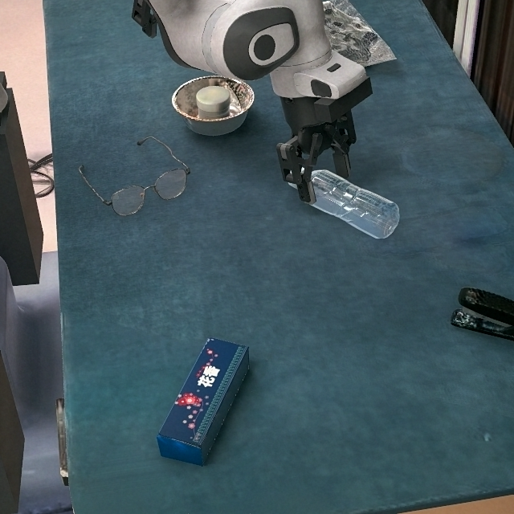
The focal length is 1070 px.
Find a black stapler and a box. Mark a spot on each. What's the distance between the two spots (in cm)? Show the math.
Black stapler: at (494, 316), depth ≈ 132.8 cm
Box: at (230, 367), depth ≈ 127.3 cm
Gap in the image plane ≈ 33.3 cm
Depth gap = 132.8 - 127.3 = 5.5 cm
Total distance = sqrt(gap in the image plane^2 + depth gap^2) = sqrt(33.3^2 + 5.5^2) = 33.8 cm
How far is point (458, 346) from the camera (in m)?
1.341
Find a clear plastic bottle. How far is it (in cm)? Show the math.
Position in the image: (365, 211)
Opposite edges: (343, 220), (360, 187)
Size in the image = sqrt((360 - 343)^2 + (220 - 187)^2) = 37 px
Real size ≈ 5.3 cm
Depth = focal length * real size / size in the image = 1070 * 5.3 / 37 = 153.3 cm
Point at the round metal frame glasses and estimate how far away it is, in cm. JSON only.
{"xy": [125, 204], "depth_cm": 153.6}
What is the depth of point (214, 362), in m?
1.279
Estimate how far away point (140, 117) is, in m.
1.748
